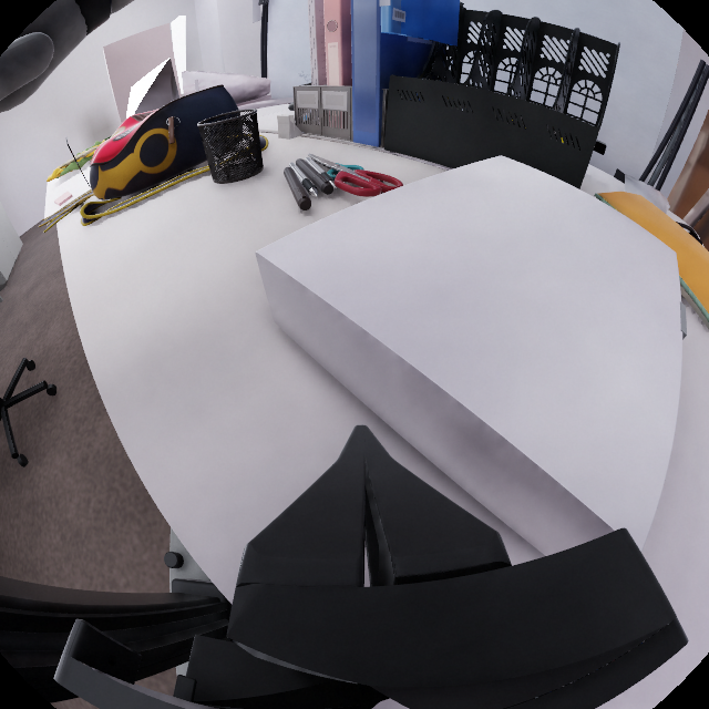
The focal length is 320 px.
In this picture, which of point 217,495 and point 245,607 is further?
point 217,495

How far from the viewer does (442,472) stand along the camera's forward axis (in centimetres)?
15.5

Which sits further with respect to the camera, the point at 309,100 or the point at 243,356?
the point at 309,100

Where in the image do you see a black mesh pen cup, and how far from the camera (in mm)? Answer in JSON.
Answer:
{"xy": [238, 170], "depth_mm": 383}

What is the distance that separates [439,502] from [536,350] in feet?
0.32

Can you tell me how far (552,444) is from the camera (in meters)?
0.10

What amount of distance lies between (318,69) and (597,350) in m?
0.65

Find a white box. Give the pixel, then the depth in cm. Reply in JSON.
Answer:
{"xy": [475, 304], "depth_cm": 14.0}

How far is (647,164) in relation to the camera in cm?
45.8

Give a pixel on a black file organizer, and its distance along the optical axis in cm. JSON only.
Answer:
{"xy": [414, 130], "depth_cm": 40.3}

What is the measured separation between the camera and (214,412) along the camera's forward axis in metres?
0.18

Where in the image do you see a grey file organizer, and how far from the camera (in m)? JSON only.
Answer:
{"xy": [314, 93], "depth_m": 0.466}

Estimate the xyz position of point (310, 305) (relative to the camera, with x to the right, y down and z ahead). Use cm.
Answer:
(-2.2, -2.5, 15.7)

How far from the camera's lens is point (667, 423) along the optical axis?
97mm

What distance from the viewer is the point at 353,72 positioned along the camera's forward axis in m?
0.38

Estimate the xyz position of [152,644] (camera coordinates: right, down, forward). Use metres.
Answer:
(-0.236, 0.338, 0.206)

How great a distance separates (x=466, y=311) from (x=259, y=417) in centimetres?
12.5

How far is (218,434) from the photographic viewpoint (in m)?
0.17

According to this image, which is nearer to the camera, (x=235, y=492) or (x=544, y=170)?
(x=235, y=492)

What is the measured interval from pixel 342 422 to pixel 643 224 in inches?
20.18

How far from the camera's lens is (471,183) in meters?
0.23
